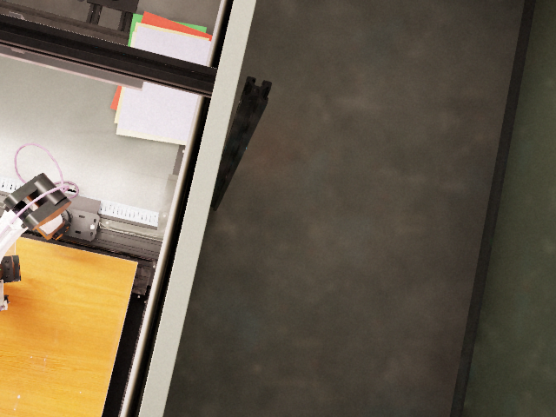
[request] From this vantage point, how far off is point (363, 415), in m?
[reply] Roughly 2.93 metres from the viewpoint.
[request] camera to the cream sheet at (159, 138) distance pls
Answer in m.
[reply] About 2.17 metres from the camera.
[request] camera to the red sheet at (148, 16) distance pls
Answer in m.
[reply] 2.19 metres or so.
[request] how far away is point (458, 56) from the camera in this shot
Answer in m.
[reply] I'd say 3.12 metres.
[request] Work out how far point (83, 270) is from the camera's viewpoint. Answer in m.
[reply] Around 2.12 metres.
[request] Please tell me the depth of point (288, 316) as seen from the camera. Answer in m.
[reply] Its depth is about 2.94 metres.
